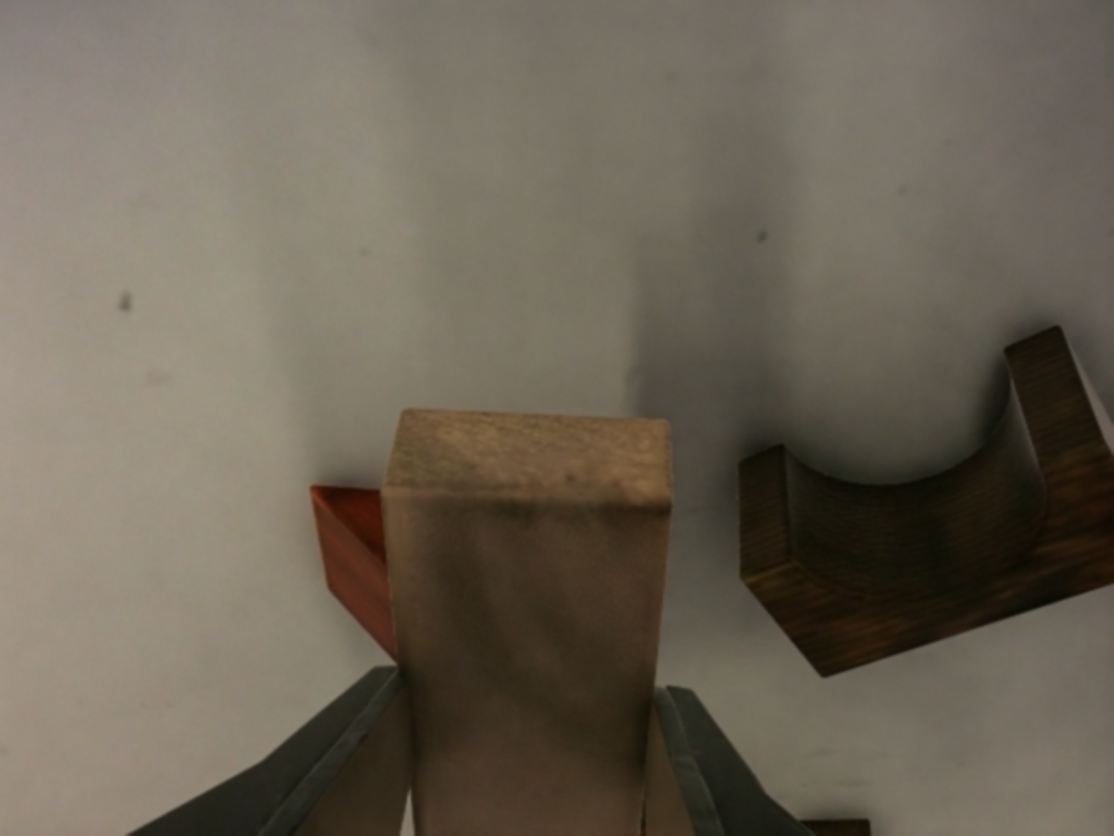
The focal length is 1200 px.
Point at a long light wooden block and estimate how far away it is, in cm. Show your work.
Location: (503, 617)
Edges: (393, 621), (661, 621)
Size in the image = 661 - 393 = 268 px
Real size ≈ 3.0 cm
Depth = focal length · real size / size in the image = 1200 · 3.0 / 268 = 13.4 cm
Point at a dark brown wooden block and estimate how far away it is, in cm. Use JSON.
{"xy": [853, 539], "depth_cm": 20.8}
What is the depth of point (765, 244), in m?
0.192
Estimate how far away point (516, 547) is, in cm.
12.6
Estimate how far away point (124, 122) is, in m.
0.190
